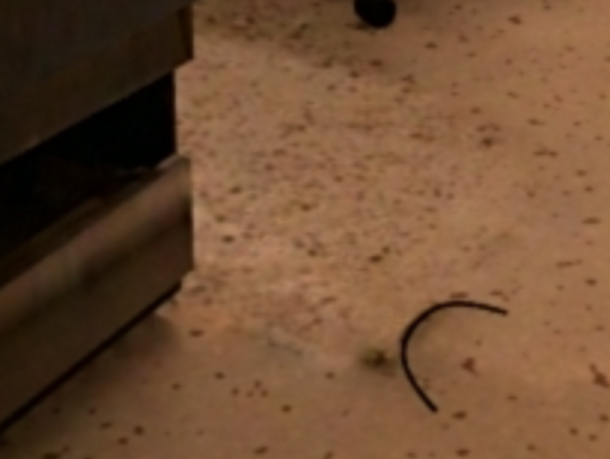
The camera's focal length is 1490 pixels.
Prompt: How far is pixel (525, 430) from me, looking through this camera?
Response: 4.8 feet

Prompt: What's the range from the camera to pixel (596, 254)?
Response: 5.7 feet

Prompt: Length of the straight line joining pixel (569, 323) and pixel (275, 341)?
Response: 1.1 feet

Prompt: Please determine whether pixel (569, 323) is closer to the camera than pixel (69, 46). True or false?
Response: false

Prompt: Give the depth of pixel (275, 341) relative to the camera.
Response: 5.2 feet

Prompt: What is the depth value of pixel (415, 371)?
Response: 5.0 feet

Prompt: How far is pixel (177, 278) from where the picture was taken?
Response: 5.0 feet

